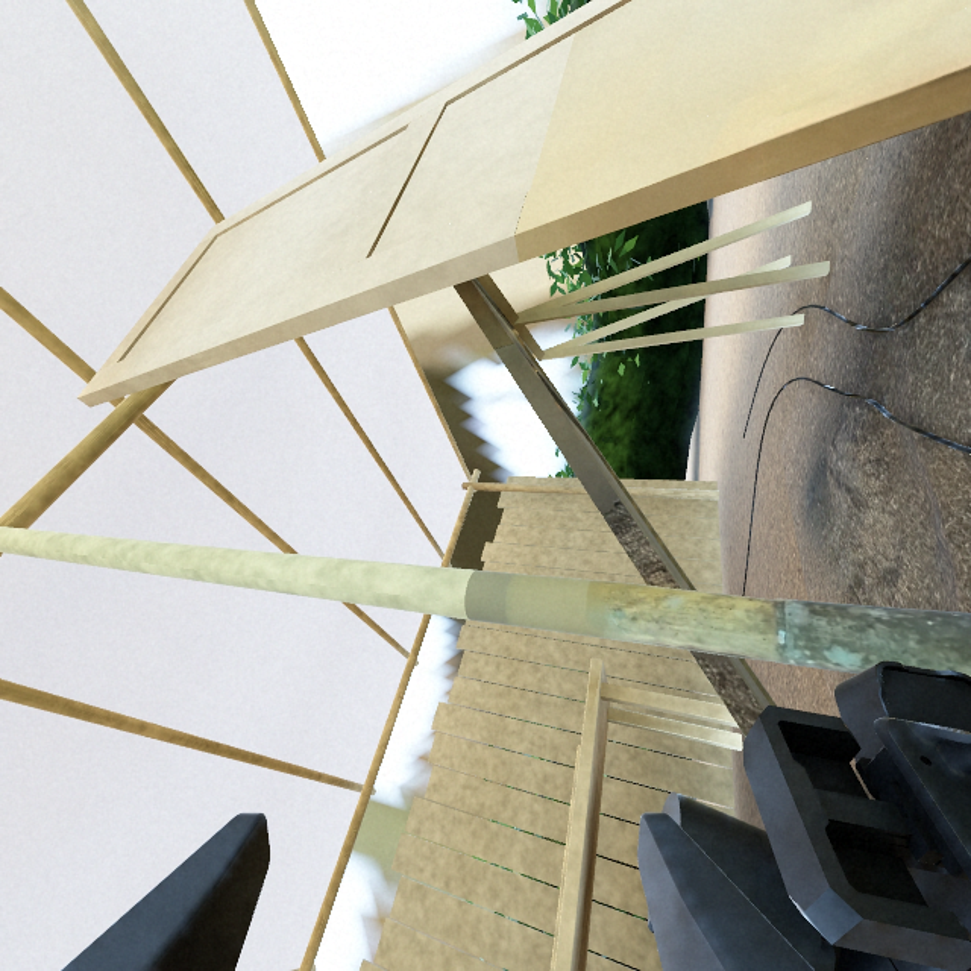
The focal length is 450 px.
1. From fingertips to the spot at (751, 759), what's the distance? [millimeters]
From the fingertips, the distance to the spot at (751, 759) comes to 146 mm.
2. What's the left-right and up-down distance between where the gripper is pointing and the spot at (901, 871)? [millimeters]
The alignment correction needed for the spot at (901, 871) in the gripper frame is 135 mm right and 75 mm down.
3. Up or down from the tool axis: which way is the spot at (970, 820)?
In gripper coordinates, the vertical direction toward the spot at (970, 820) is down.
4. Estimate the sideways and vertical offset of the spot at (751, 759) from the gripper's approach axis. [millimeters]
The alignment correction needed for the spot at (751, 759) in gripper coordinates is 104 mm right and 61 mm down.
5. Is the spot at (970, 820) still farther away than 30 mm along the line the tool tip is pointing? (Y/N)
Y
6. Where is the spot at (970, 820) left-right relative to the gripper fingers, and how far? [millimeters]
I need to move sideways to line up with the spot at (970, 820), and the move is 146 mm right.
